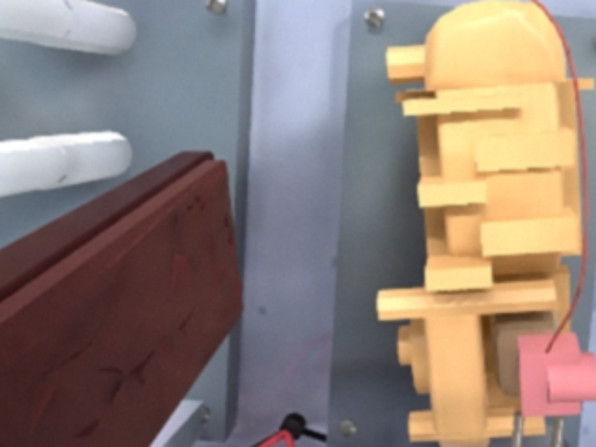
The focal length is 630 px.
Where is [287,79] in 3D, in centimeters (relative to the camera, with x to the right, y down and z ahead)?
(-0.2, -3.9, 17.4)

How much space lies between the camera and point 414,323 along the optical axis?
0.359 ft

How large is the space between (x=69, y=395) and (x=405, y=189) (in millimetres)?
119

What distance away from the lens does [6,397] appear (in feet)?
0.158

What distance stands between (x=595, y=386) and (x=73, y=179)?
123 millimetres

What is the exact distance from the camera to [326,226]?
180mm

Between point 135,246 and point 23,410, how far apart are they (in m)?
0.016

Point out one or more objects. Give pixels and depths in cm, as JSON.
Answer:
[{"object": "black cord", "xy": [298, 423], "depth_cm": 18.8}, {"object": "tan subassembly", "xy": [472, 297], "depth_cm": 9.2}]

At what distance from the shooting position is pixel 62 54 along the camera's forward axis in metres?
0.180

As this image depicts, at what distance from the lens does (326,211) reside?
0.179 meters

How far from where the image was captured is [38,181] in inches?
5.88

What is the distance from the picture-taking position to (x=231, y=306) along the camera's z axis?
0.084m

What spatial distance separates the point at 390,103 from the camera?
0.160 m

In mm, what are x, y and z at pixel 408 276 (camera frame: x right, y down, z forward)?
(30, 14, 167)
